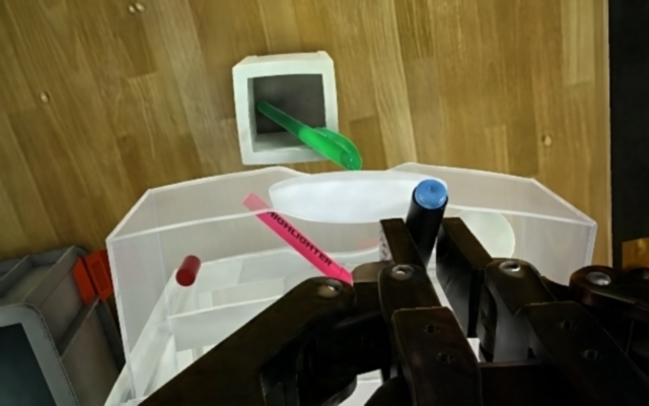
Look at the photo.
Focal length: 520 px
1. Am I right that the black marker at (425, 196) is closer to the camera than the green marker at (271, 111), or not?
Yes.
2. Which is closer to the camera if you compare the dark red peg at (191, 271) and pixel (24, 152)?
dark red peg at (191, 271)
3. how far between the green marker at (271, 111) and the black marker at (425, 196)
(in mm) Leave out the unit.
281
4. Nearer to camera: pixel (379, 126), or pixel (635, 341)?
pixel (635, 341)
